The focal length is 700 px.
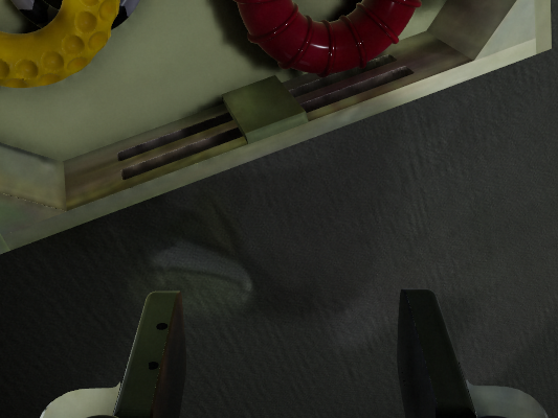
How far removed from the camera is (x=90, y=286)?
5.389 ft

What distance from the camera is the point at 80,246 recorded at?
1.581 m

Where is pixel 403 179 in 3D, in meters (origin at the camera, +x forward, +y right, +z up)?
(1.740, 0.311, 0.075)

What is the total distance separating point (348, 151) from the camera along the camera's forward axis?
5.425ft

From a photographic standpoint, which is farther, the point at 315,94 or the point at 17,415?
the point at 17,415

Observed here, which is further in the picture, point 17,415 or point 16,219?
point 17,415

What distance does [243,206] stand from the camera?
1649 mm

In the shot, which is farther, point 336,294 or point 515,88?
point 336,294

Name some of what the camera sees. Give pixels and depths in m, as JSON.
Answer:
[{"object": "red ring", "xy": [381, 21], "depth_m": 0.330}]

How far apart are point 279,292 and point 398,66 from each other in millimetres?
1496

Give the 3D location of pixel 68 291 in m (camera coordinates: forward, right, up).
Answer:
(1.631, -0.492, -0.192)

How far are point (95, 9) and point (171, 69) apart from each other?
6.0cm

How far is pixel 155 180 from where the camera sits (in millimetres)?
311

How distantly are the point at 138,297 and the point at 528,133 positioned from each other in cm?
106.2

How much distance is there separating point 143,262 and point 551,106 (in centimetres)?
108.3

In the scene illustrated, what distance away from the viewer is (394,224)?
1.804 metres

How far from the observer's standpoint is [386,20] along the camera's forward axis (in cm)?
33.1

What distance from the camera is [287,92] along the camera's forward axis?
13.21 inches
